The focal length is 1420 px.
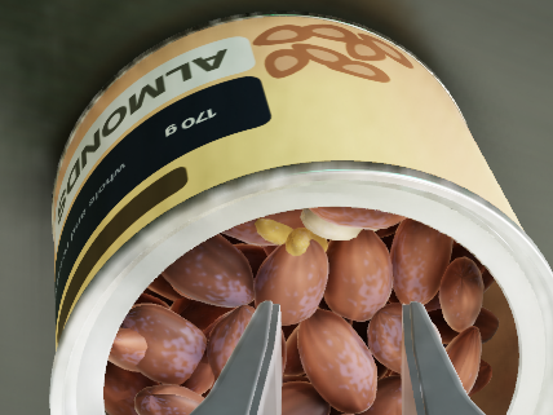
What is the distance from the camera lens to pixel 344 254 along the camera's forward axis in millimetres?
238

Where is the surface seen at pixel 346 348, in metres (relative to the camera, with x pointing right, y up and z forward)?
(0.012, -0.025, 0.246)

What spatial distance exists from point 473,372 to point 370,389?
19mm

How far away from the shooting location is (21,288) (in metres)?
0.285

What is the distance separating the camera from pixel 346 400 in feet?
0.820

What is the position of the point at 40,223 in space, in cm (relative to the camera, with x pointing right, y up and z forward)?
(-4.6, -0.3, 27.8)

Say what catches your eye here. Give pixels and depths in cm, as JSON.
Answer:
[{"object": "almond", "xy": [299, 273], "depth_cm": 23.5}]

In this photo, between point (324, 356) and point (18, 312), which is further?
point (18, 312)

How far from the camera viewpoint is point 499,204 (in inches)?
8.90

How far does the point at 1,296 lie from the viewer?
0.285m

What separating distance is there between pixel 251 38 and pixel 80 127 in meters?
0.037

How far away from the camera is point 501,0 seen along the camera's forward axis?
0.879 feet

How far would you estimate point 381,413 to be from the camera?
0.254 m

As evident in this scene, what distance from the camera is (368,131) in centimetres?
22.3

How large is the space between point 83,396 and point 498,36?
4.19 inches

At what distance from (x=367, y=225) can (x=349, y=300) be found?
1.7cm
